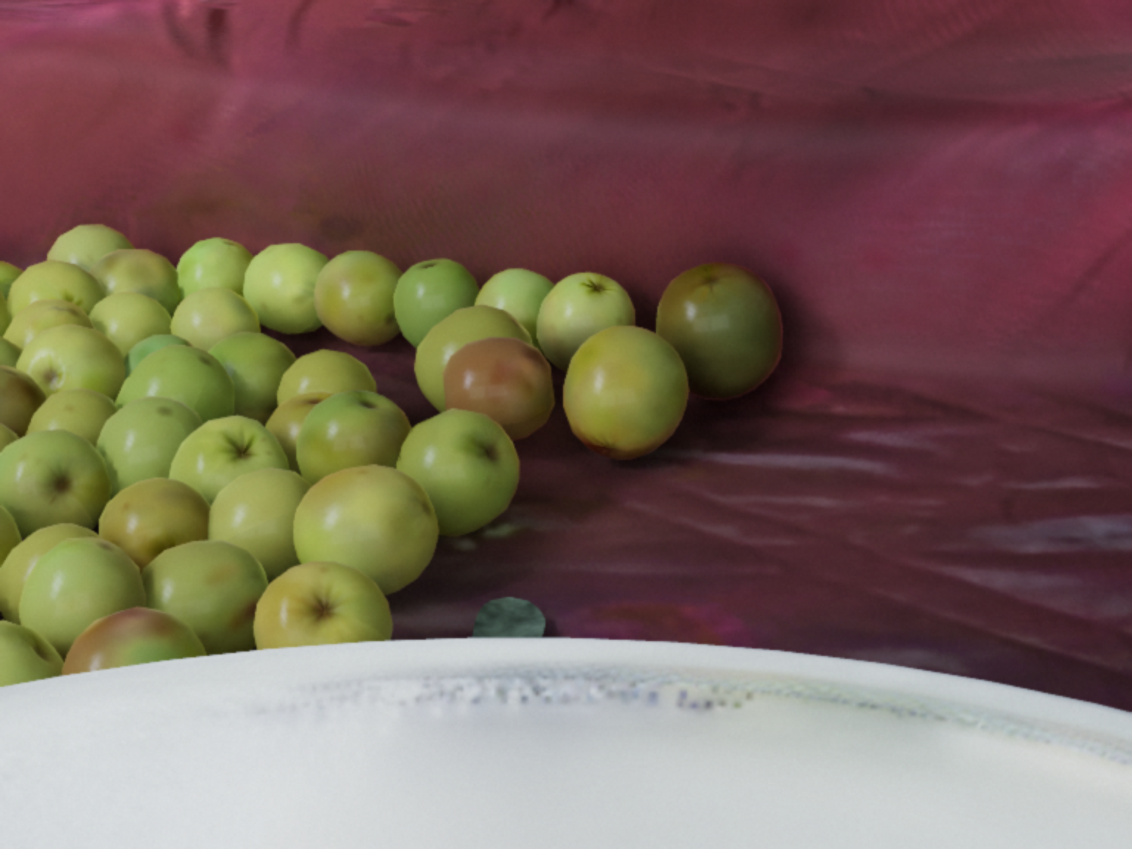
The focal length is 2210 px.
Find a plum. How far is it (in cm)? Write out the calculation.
Position in the image: (357, 302)
Opposite edges: (355, 344), (360, 250)
Apparent size = sqrt((360 - 355)^2 + (344 - 250)^2) = 94 px
True size ≈ 3.2 cm
Depth = focal length * true size / apparent size = 2210 * 3.2 / 94 = 75.2 cm
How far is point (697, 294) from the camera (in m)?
0.669
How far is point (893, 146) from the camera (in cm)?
65.7
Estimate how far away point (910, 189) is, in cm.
65.9
